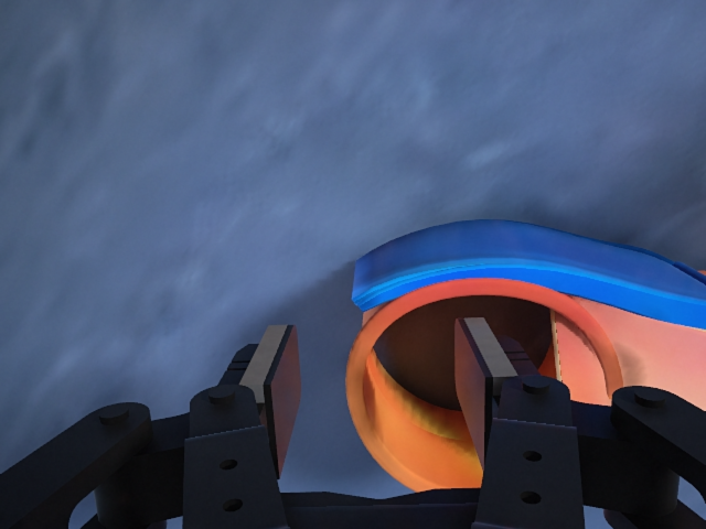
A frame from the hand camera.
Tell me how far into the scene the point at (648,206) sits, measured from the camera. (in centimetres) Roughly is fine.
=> ~21cm.
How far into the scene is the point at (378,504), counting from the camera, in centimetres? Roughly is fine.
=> ~8cm.
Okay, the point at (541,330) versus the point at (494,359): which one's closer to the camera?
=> The point at (494,359).
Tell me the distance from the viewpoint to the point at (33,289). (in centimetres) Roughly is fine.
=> ~22cm.
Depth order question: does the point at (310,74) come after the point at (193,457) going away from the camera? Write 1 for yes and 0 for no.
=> 1
